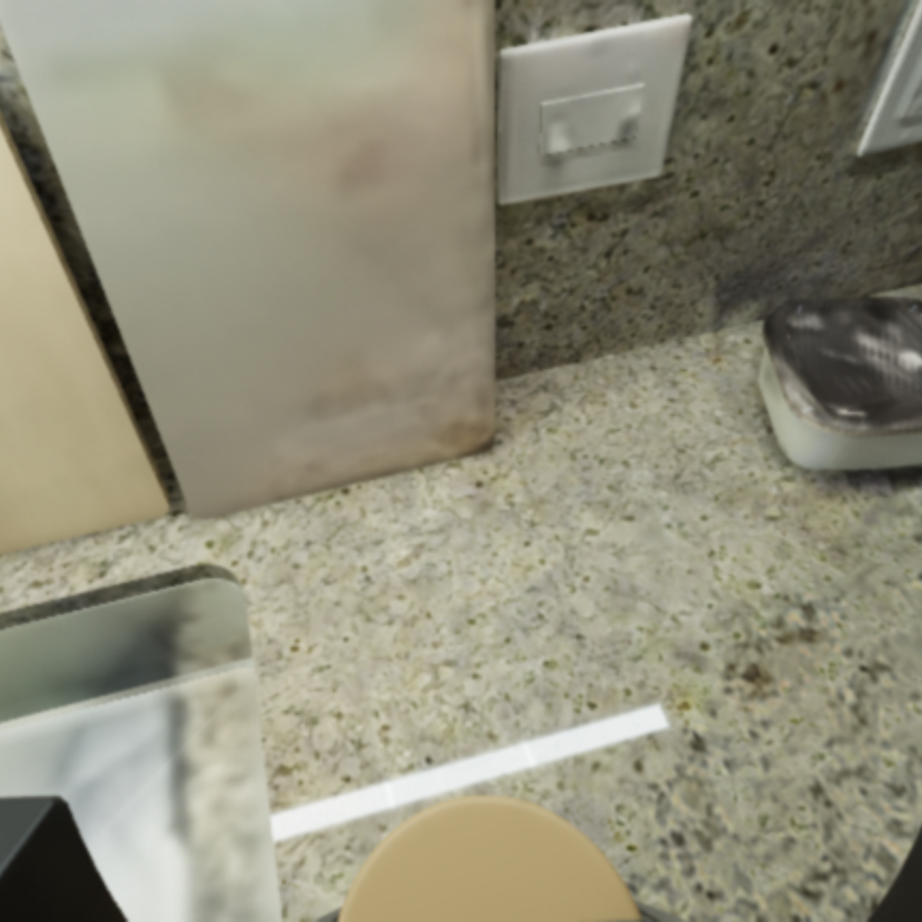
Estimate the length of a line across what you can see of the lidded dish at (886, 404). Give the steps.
Actual size ≈ 13.3 cm
Opposite edges: (878, 297), (878, 469)
Apparent size = 469 - 297 = 172 px
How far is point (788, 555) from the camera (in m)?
0.510
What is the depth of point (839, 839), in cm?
40.0
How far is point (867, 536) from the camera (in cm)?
51.6
